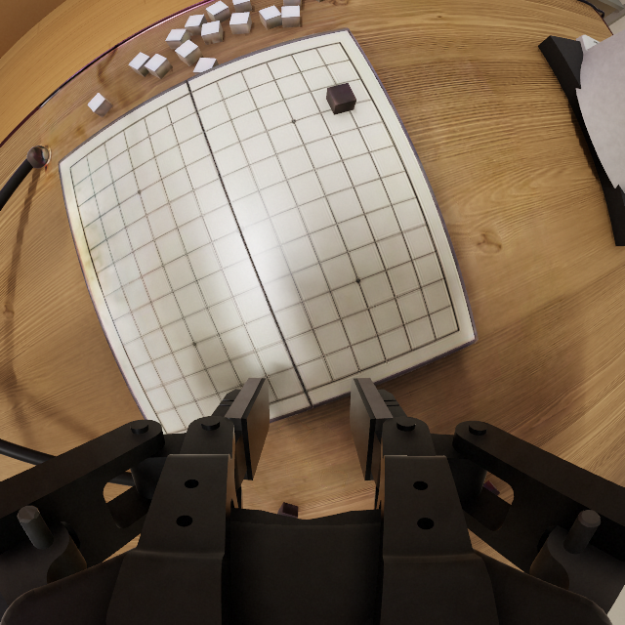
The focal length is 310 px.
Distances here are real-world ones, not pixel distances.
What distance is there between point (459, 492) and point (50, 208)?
257 millimetres

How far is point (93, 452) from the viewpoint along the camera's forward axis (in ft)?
0.172

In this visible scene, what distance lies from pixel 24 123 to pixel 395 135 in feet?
0.902

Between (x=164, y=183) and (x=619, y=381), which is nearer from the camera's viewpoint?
(x=164, y=183)

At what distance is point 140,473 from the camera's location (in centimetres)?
6.2

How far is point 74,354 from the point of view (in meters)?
0.161

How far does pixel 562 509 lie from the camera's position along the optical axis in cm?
3.6

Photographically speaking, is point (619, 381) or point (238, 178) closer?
point (238, 178)

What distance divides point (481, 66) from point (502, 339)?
181 millimetres

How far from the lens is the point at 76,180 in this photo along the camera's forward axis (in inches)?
5.09

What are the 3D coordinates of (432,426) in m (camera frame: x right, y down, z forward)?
(0.074, 0.070, 0.171)

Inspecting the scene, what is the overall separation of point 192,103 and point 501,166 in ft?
0.587

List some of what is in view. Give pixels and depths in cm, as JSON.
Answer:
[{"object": "white cube", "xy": [156, 65], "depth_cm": 12.4}, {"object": "dark cube", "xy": [338, 103], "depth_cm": 11.8}]

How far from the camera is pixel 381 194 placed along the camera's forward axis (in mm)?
135

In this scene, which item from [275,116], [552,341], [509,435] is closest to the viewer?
[509,435]

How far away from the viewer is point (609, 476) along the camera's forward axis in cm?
19.2

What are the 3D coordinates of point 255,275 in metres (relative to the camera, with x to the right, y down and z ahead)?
(-0.026, -0.017, 0.140)

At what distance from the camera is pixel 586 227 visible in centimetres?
15.3
